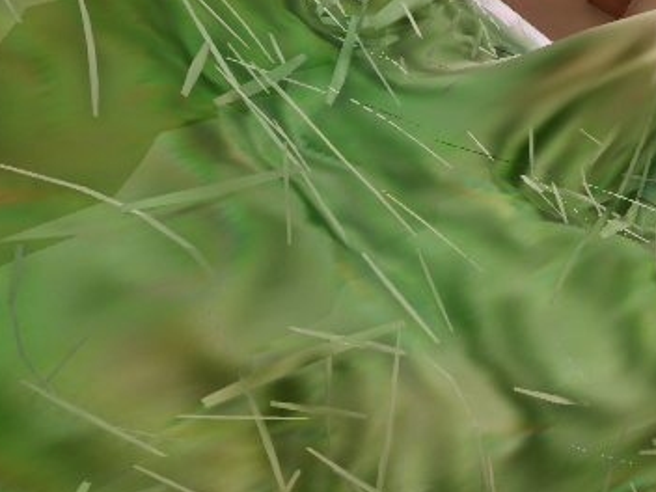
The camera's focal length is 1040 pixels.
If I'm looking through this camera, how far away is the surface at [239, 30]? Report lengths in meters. 0.484 m
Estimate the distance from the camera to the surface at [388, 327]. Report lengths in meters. 0.389 m
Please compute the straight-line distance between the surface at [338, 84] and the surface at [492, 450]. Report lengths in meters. 0.180 m
